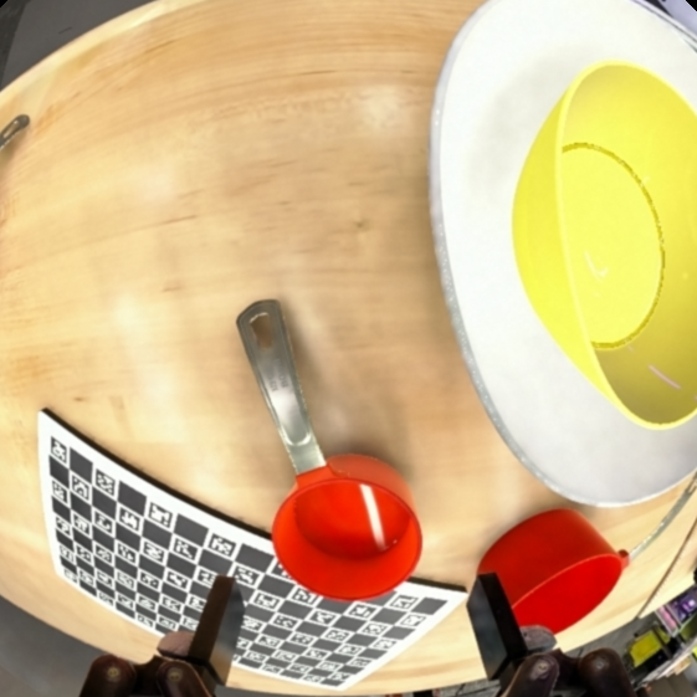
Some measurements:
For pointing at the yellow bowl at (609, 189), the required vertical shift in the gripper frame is up.
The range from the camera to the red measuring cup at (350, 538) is 6.0 inches.
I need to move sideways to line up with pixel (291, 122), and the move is 1.1 inches left.
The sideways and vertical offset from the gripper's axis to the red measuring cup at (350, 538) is 0.1 inches left and 0.6 inches down.
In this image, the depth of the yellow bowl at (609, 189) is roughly 3.8 inches.
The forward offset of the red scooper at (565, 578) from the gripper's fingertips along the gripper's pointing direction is 1.5 inches.
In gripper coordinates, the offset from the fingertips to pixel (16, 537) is 13.3 inches left, 4.5 inches down and 2.1 inches forward.
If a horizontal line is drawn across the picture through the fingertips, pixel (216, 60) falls above it.
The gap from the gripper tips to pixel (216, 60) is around 9.2 inches.
